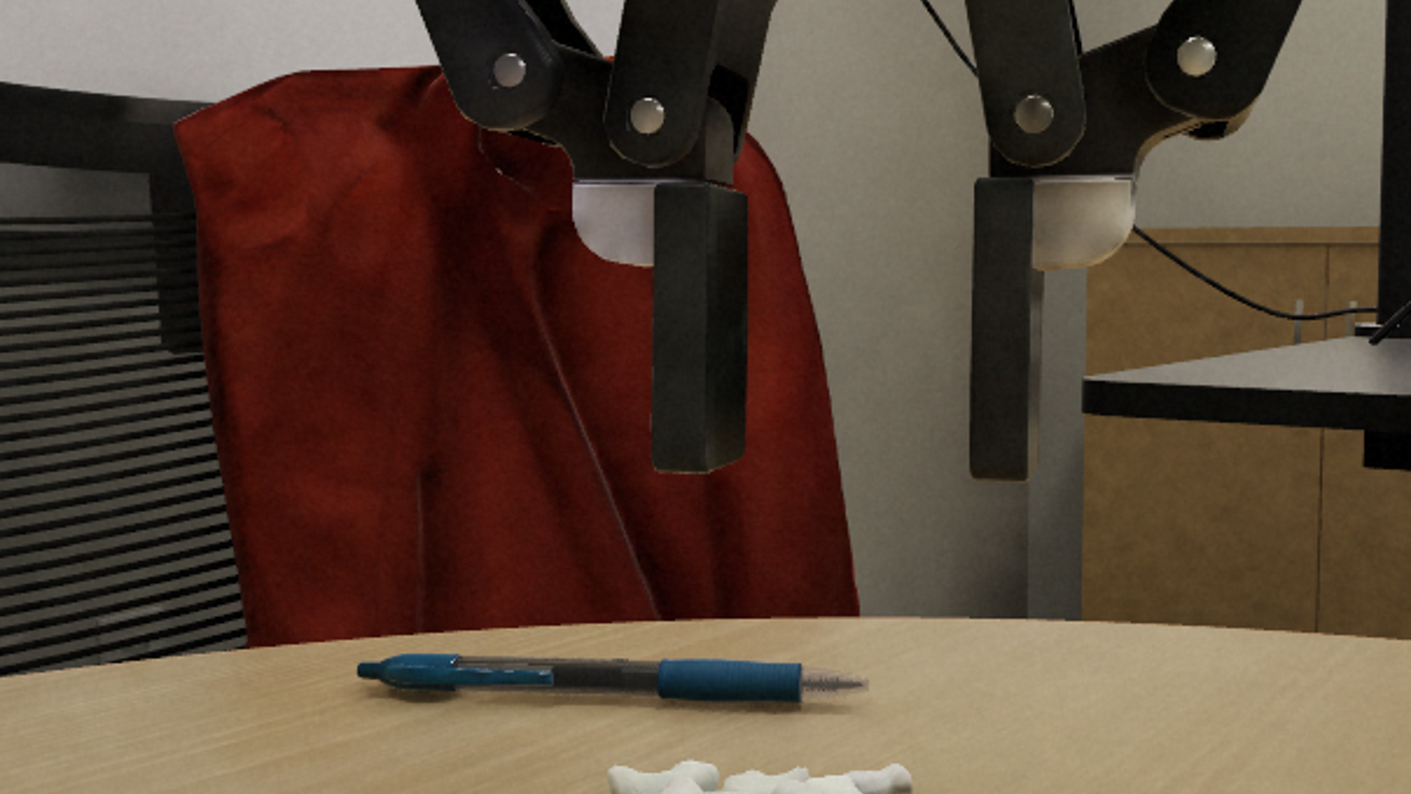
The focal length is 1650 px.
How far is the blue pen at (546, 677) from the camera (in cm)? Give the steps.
Actual size ≈ 14.4 cm
Endpoints: (357, 674), (868, 683)
Size in pixels = √((868 − 357)² + (683 − 674)²) = 511 px
Distance from the camera = focal length × actual size / size in pixels = 1650 × 14.4 / 511 = 46.5 cm
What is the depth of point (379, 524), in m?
0.667
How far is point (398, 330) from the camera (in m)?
0.714
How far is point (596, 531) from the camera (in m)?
0.713
